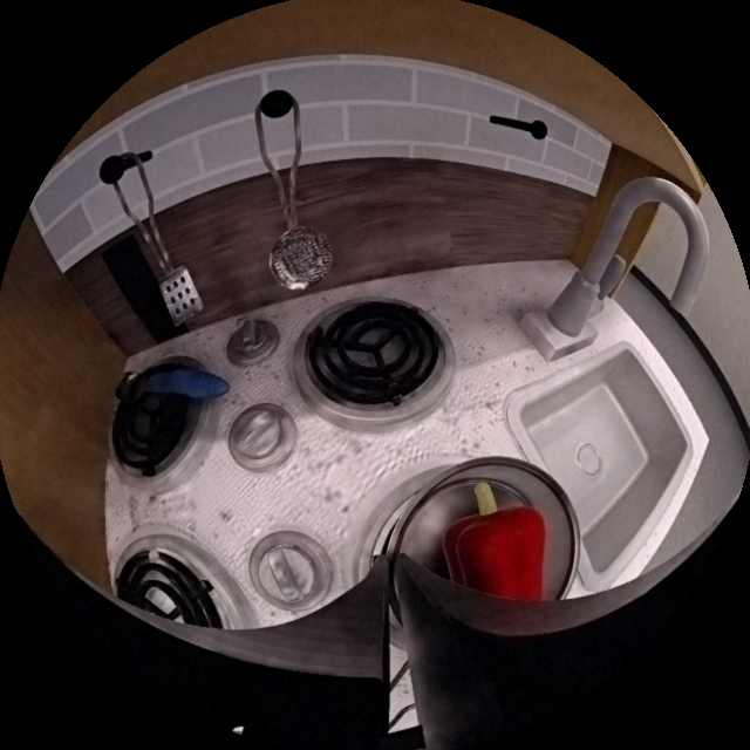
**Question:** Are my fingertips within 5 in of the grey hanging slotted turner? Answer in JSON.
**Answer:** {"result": false}

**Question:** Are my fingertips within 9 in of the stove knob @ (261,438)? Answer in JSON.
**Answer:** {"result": true}

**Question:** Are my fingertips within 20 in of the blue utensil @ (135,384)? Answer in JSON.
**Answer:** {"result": true}

